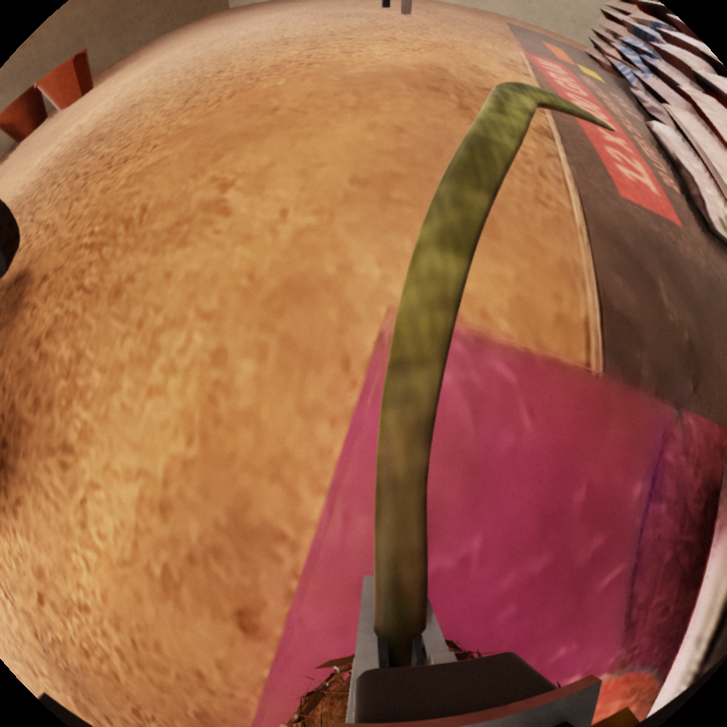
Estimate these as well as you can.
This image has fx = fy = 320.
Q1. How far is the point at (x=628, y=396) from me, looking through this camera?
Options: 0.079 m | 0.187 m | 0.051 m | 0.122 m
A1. 0.187 m

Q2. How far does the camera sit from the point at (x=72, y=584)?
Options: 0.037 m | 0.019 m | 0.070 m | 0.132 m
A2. 0.132 m

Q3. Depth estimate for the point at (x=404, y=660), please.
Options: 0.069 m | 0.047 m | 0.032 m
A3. 0.069 m

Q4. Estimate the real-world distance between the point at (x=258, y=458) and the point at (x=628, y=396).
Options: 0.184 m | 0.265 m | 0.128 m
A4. 0.265 m

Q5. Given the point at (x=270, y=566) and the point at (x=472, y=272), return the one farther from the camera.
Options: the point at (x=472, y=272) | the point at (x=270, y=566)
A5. the point at (x=472, y=272)

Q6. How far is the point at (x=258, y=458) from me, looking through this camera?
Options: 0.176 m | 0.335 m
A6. 0.176 m

